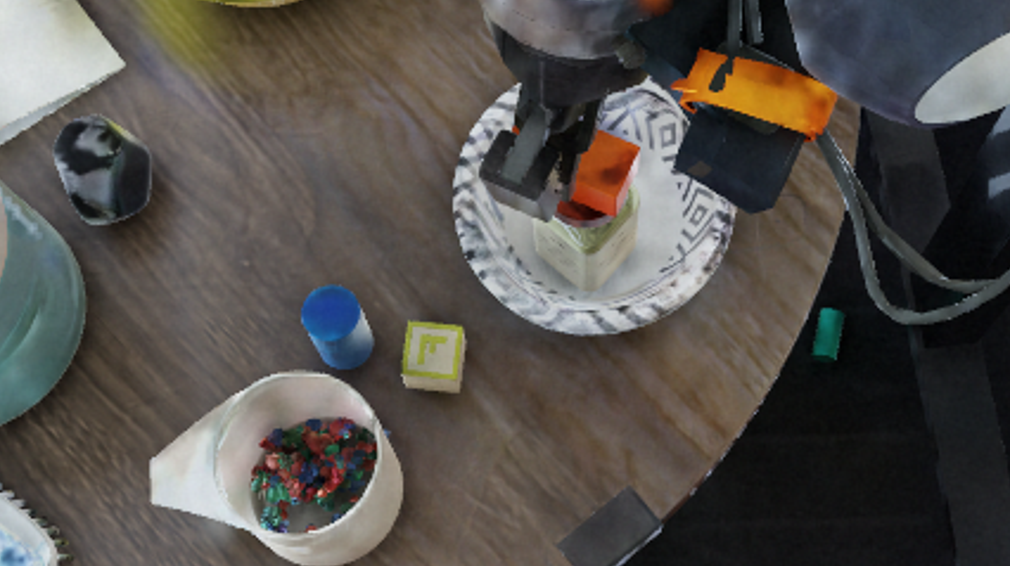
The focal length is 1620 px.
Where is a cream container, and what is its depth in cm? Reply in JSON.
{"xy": [231, 441], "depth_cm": 77.1}
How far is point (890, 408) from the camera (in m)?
1.934
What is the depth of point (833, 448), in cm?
191.4
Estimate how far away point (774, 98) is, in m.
0.563
